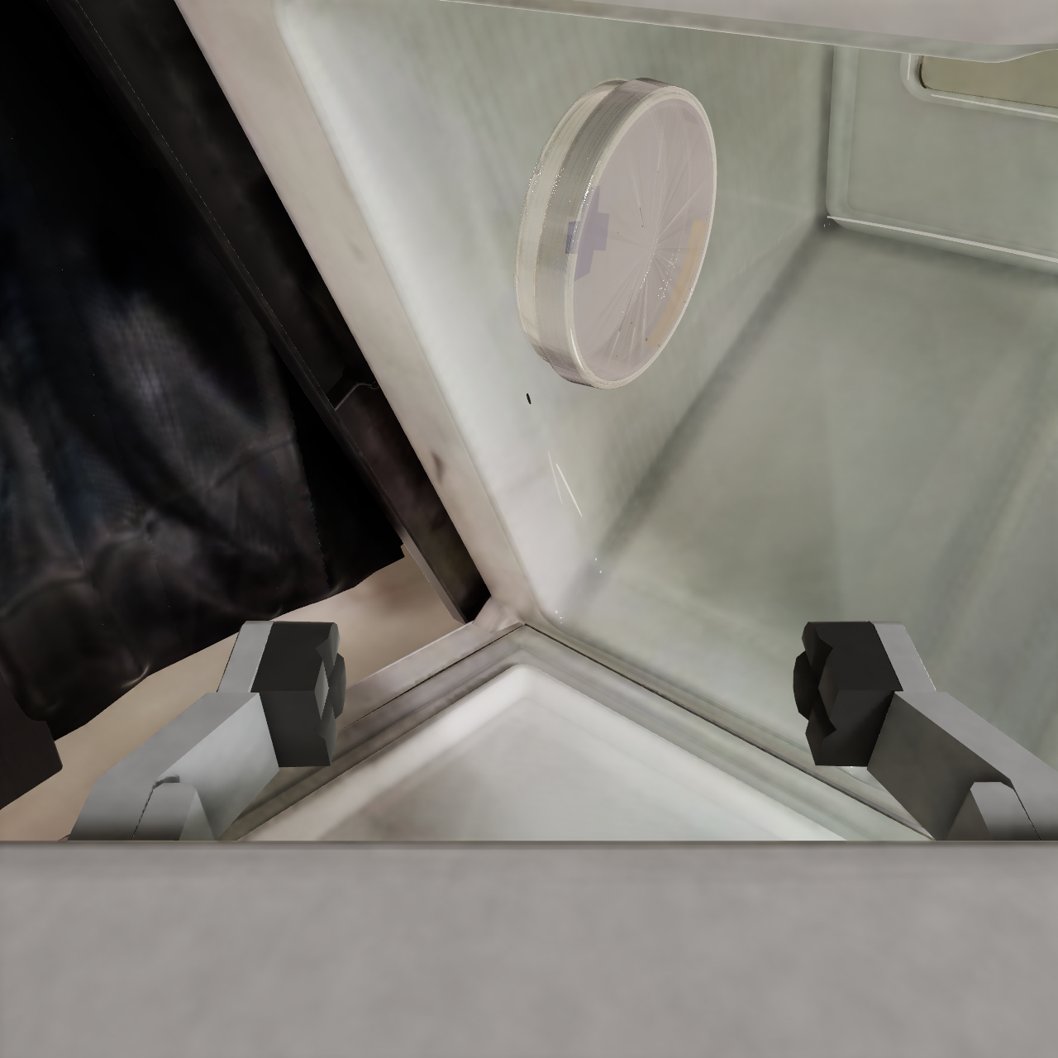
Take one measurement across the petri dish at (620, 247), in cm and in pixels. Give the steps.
Real size ≈ 9.0 cm
Edge pixels: (586, 385), (662, 81)
Size in pixels = √((662 - 586)² + (385 - 81)²) = 313 px
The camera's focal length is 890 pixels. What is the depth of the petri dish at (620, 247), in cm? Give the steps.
Distance = focal length · real size / size in pixels = 890 · 9.0 / 313 = 25.6 cm
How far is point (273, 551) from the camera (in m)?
0.336
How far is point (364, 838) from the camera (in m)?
0.270
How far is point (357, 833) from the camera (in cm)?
27.2
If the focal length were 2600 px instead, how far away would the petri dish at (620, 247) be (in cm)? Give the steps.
Distance = focal length · real size / size in pixels = 2600 · 9.0 / 313 = 74.8 cm
